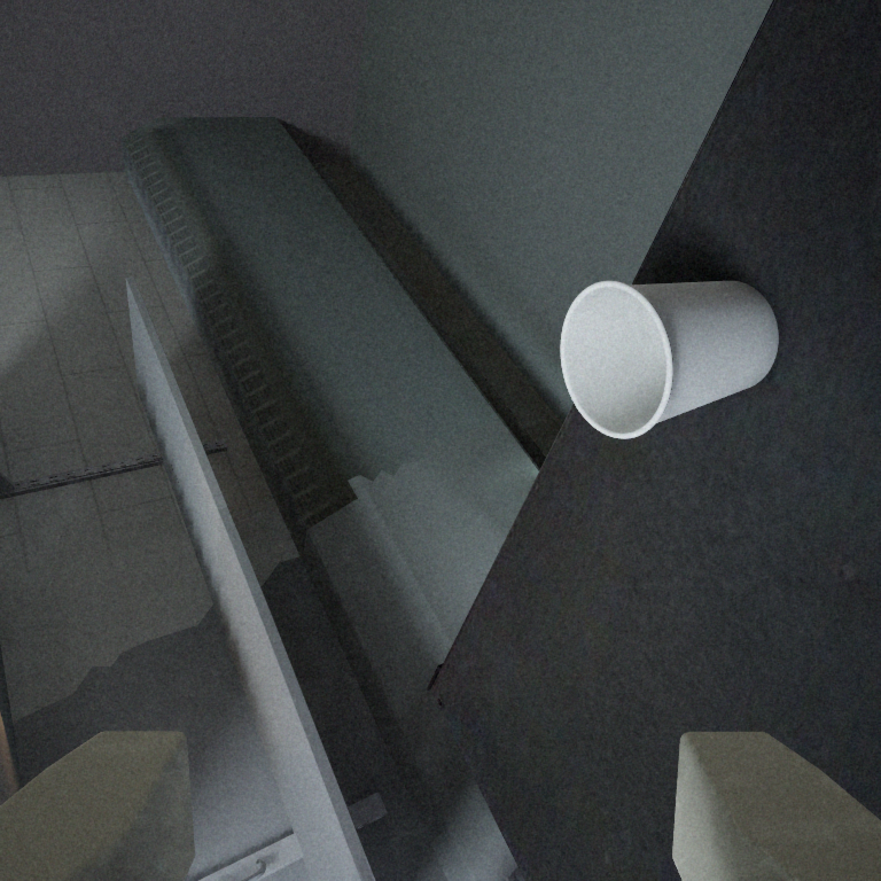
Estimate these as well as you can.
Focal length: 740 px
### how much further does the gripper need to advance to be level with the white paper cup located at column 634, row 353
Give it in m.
0.336 meters.

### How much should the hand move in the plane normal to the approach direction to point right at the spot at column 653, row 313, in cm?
10.2 centimeters to the right, 7.3 centimeters up.

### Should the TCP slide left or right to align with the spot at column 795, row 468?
Right.

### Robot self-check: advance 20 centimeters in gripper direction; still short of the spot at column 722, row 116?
Yes.

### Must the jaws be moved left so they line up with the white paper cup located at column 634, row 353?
No.

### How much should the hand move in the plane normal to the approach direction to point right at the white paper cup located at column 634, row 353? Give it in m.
0.117 meters to the right, 0.048 meters up.

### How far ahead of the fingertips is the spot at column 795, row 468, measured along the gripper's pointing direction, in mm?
293 millimeters.

